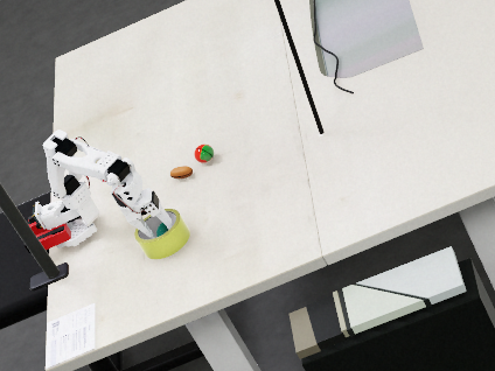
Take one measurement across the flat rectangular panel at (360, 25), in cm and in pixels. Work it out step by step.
Actual size ≈ 22.2 cm
Opposite edges: (315, 39), (411, 10)
Size in pixels = √((411 − 315)² + (39 − 10)²) = 100 px
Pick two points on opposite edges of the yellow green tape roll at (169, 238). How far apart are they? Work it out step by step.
Actual size ≈ 9.7 cm
Opposite edges: (142, 249), (184, 221)
Size in pixels = √((184 − 142)² + (249 − 221)²) = 50 px
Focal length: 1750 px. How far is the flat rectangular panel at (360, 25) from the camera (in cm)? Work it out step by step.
Distance = focal length × actual size ÷ size in pixels = 1750 × 22.2 ÷ 100 = 388.5 cm
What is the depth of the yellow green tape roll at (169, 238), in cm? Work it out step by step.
Distance = focal length × actual size ÷ size in pixels = 1750 × 9.7 ÷ 50 = 339.5 cm
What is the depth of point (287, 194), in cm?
337.1
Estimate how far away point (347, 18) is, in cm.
377.2
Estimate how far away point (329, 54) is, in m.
3.69
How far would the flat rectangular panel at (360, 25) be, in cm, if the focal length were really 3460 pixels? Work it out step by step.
Distance = focal length × actual size ÷ size in pixels = 3460 × 22.2 ÷ 100 = 768.1 cm
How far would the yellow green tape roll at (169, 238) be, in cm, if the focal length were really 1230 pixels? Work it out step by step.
Distance = focal length × actual size ÷ size in pixels = 1230 × 9.7 ÷ 50 = 238.6 cm
